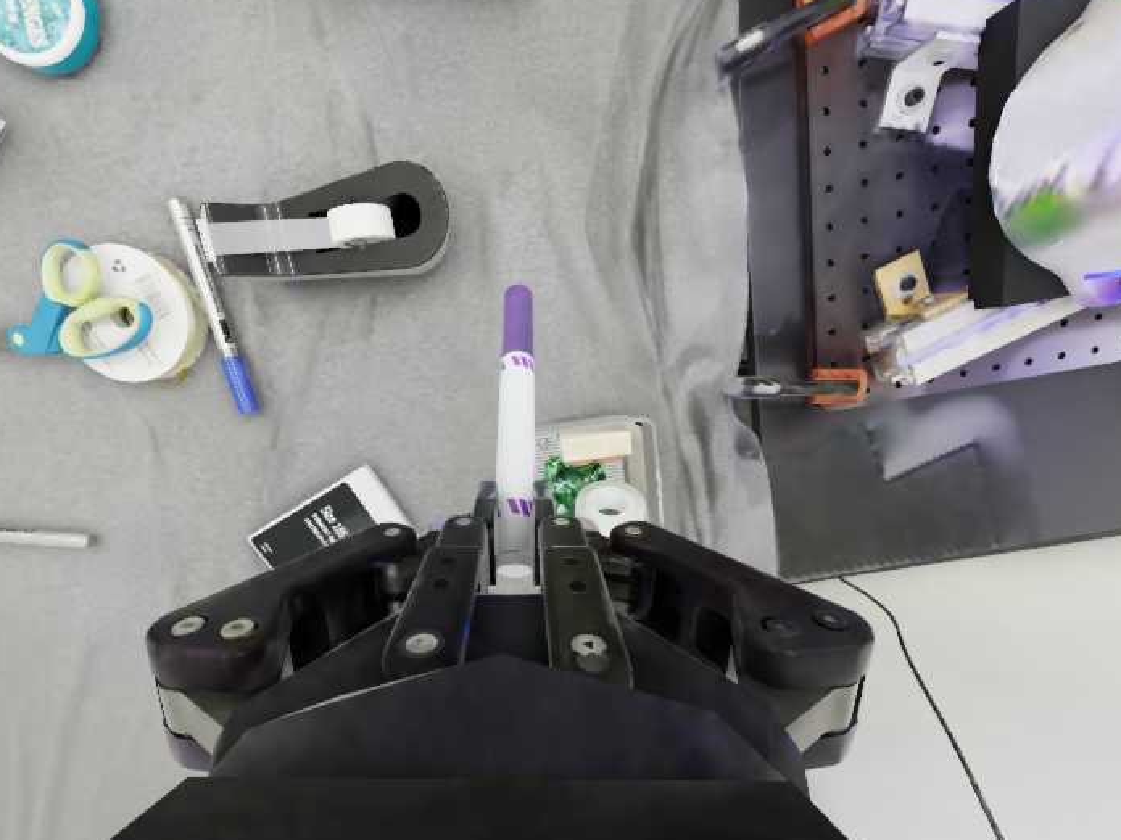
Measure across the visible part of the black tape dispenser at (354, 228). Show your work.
Real size ≈ 15.9 cm
Edges: (207, 261), (449, 207)
Apparent size = √((449 - 207)² + (261 - 207)²) = 248 px
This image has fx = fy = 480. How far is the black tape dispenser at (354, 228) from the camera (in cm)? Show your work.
Depth = focal length · real size / apparent size = 480 · 15.9 / 248 = 30.8 cm
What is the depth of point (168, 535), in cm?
42.9
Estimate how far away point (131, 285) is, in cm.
35.8
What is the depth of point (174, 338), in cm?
36.6
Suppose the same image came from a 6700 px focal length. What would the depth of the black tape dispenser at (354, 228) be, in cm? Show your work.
Depth = focal length · real size / apparent size = 6700 · 15.9 / 248 = 429.6 cm
